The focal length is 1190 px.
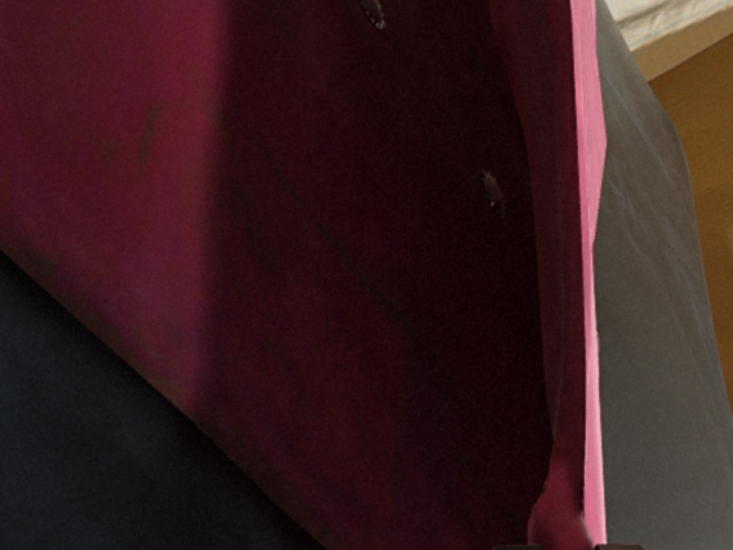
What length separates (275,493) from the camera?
276mm

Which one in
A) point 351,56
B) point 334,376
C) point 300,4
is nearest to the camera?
point 334,376

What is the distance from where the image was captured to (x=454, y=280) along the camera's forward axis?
42.2 centimetres

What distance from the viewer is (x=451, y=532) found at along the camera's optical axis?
0.34 m

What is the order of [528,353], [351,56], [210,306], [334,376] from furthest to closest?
[528,353] > [351,56] > [334,376] > [210,306]

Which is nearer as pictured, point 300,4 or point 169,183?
point 169,183

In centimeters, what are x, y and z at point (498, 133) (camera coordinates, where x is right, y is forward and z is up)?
(6.0, 54.0, 6.4)

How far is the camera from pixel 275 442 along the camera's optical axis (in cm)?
28.0

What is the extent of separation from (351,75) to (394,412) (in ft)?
0.42

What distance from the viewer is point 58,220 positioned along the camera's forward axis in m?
0.24

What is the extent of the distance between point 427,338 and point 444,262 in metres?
0.05

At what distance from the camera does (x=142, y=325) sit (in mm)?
249

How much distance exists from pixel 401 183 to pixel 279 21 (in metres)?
0.08

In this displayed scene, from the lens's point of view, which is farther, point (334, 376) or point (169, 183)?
point (334, 376)

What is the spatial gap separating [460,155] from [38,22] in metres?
0.25

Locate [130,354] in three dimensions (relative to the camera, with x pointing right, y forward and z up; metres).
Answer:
(-0.049, 0.246, -0.016)

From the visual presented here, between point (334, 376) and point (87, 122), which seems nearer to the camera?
point (87, 122)

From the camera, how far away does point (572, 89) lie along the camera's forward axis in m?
0.21

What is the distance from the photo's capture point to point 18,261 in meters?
0.23

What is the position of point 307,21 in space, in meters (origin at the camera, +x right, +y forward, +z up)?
(-0.019, 0.387, 0.082)

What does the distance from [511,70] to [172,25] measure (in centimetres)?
11.5

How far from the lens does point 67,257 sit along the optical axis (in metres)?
0.23

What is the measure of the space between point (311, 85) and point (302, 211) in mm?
54
